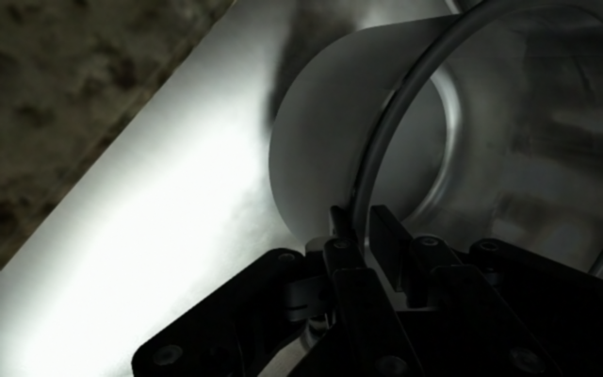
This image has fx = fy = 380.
Quick one: depth of point (126, 98)?
Answer: About 100mm
Are the camera and point (122, 12) separated by more than 49mm? Answer yes or no.
Answer: Yes
Quick one: depth of point (348, 147)?
Answer: About 163mm
Judging by depth only, is point (57, 80) nearer to the viewer than point (357, 116)? Answer yes or no.
Answer: Yes
Check which of point (134, 22) and point (89, 195) is farther from the camera.
Answer: Point (89, 195)
Find the distance between point (122, 12) and point (134, 22).
Answer: About 3mm
